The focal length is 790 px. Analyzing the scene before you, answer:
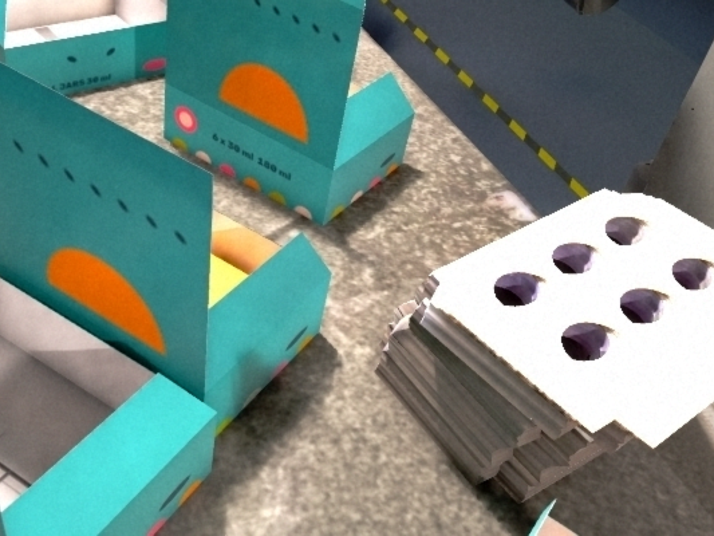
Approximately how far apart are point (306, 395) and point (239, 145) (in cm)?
27.1

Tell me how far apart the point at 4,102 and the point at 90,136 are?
63 millimetres

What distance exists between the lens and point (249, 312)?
0.51 meters

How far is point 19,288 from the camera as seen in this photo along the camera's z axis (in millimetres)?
536

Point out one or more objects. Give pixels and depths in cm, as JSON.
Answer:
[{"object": "white holed insert", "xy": [686, 383], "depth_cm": 47.1}]

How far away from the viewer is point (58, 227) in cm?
46.5

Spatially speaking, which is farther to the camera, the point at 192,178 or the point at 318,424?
the point at 318,424

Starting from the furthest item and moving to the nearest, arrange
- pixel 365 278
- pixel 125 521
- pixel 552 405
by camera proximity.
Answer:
pixel 365 278, pixel 552 405, pixel 125 521

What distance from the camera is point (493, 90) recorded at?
2.40 m

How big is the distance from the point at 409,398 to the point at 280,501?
12.4cm

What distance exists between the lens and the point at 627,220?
609mm

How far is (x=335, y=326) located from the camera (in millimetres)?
635

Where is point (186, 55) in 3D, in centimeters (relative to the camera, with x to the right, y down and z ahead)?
(-15.4, -19.2, 71.5)

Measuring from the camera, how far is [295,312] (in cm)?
55.8

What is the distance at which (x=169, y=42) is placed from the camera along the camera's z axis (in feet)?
2.36

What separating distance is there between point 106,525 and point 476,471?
244 millimetres

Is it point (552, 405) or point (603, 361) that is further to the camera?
point (603, 361)

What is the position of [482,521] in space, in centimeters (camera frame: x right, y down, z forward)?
(8.3, 16.7, 52.4)
